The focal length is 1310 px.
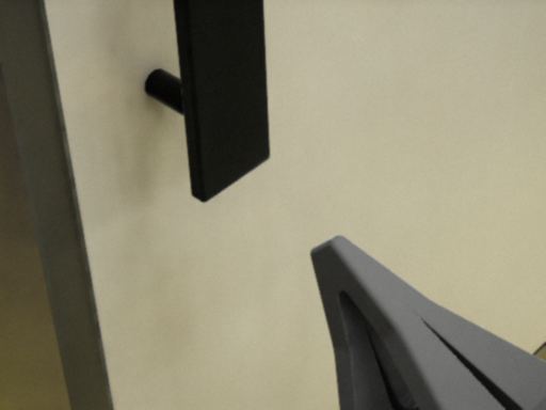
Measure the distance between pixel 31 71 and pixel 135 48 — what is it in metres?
0.040

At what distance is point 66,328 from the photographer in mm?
431

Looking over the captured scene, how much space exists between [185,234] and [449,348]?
0.399ft

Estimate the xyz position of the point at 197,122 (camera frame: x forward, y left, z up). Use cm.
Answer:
(37.7, 2.2, 2.4)

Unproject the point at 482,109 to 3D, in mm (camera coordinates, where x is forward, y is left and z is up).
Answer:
(584, -94, 43)

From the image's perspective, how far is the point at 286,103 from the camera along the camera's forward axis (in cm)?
46.8

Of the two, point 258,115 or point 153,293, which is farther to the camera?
point 153,293

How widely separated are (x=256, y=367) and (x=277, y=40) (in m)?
0.152

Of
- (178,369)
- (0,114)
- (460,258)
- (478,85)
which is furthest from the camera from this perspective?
(460,258)

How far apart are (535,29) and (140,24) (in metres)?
0.252

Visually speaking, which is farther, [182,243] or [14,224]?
[182,243]

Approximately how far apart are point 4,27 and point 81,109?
0.045 m

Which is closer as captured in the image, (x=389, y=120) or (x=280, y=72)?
(x=280, y=72)

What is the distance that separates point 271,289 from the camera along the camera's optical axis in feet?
1.699

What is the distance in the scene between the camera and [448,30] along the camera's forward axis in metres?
0.530

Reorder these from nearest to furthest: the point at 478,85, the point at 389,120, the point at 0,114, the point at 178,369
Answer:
the point at 0,114 < the point at 178,369 < the point at 389,120 < the point at 478,85

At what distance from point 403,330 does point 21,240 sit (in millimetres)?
124

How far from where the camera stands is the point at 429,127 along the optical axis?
0.555 meters

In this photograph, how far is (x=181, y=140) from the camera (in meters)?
0.433

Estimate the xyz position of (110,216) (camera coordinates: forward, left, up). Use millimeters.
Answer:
(423, 53, -4)

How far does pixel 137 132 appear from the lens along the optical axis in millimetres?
414

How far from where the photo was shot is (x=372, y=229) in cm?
55.7

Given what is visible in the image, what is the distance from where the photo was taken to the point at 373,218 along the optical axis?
1.817 ft
